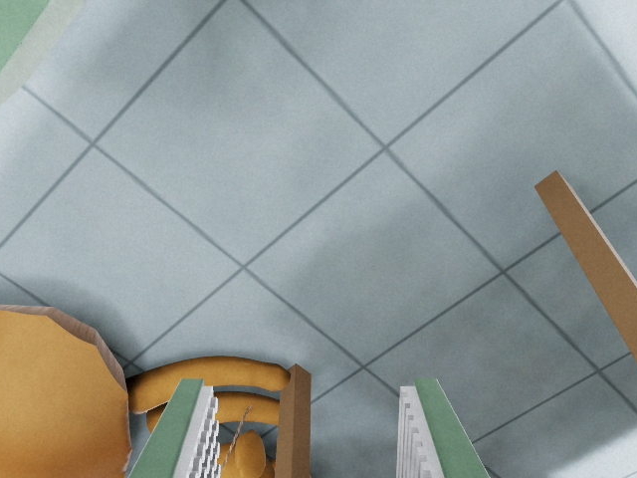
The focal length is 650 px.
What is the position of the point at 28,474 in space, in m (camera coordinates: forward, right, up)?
(1.114, -0.501, -0.407)

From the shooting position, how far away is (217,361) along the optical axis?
48.70 inches

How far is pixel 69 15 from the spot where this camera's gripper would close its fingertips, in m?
0.813

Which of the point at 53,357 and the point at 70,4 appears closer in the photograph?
the point at 70,4

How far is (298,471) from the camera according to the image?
3.546 feet

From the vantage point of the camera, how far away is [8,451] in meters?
1.087

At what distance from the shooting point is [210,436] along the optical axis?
12.6 centimetres

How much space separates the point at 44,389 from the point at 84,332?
12.2 centimetres

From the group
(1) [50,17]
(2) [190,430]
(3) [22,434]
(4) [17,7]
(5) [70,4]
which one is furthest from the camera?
(3) [22,434]

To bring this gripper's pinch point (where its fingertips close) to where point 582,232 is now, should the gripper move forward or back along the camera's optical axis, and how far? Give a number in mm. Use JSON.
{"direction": "forward", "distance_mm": 781}

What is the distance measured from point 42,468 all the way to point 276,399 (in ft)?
1.461

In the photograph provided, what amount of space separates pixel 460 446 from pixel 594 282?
2.637ft

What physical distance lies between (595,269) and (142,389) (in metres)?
0.844

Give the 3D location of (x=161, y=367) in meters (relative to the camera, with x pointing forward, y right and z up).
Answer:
(1.265, -0.307, -0.252)

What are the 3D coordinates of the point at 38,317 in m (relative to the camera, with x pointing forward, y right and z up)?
(1.114, -0.484, -0.135)

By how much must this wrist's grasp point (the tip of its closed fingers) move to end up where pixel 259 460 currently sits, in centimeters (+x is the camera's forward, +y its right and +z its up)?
(118.0, -11.8, -40.9)

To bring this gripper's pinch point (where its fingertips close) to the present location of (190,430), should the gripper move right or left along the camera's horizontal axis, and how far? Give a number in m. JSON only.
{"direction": "left", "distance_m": 0.021}

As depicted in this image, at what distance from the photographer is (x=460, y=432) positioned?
0.114 meters

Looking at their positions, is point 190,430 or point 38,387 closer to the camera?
point 190,430

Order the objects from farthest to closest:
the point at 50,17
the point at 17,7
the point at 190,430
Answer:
the point at 50,17
the point at 17,7
the point at 190,430

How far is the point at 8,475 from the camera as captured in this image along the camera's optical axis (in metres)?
1.098

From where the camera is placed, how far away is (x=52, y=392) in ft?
3.642

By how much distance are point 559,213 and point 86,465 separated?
3.090ft

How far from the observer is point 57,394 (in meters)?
1.114

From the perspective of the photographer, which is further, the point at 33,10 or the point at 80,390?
the point at 80,390

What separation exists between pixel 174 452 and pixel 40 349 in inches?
43.85

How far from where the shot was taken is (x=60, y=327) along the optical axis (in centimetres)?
111.9
